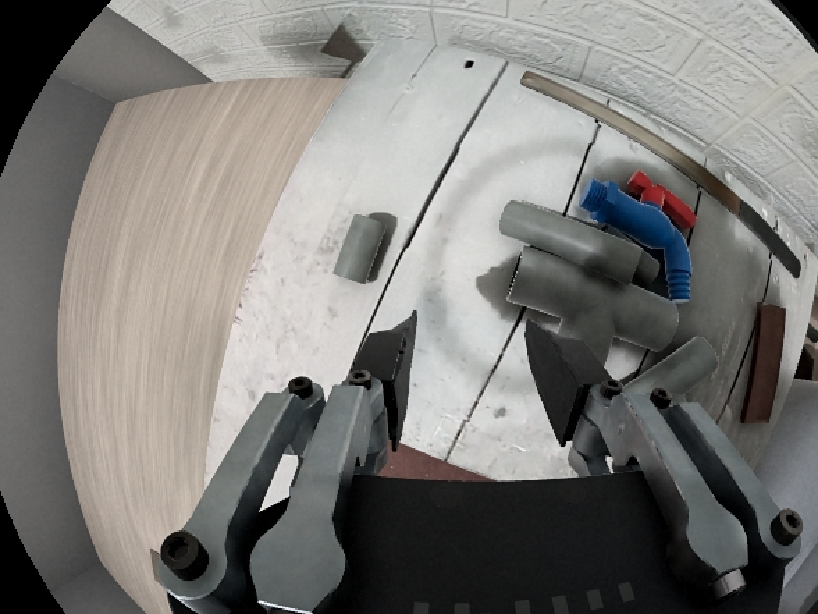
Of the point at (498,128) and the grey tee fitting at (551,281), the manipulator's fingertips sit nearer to the grey tee fitting at (551,281).
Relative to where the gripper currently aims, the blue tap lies 102mm right and 48mm up.
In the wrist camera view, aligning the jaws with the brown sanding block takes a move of 228mm right and 44mm down.
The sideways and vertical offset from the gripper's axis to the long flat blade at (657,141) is 138mm right and 106mm up.
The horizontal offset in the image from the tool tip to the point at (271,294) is 136mm left.
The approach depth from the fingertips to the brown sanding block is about 12mm.
